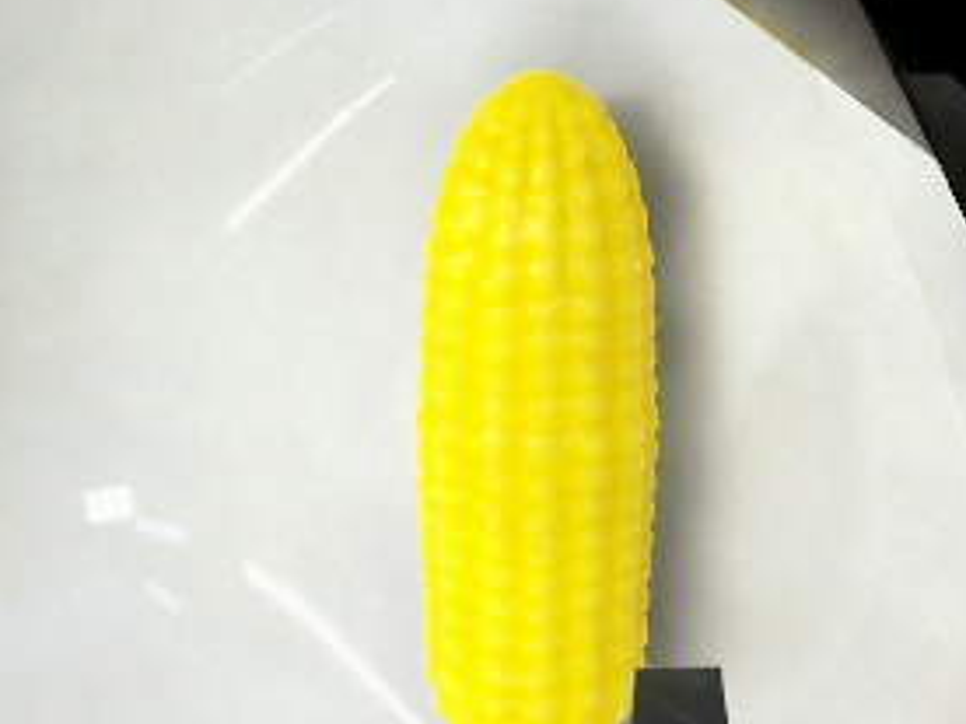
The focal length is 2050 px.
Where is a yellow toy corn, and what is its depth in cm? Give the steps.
Location: (537, 610)
Endpoints: (413, 424), (658, 424)
Size in pixels = 658 - 413 = 245 px
True size ~ 3.0 cm
Depth = focal length * true size / size in pixels = 2050 * 3.0 / 245 = 25.1 cm
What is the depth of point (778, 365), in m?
0.250
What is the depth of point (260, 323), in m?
0.301
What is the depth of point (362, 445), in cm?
29.9
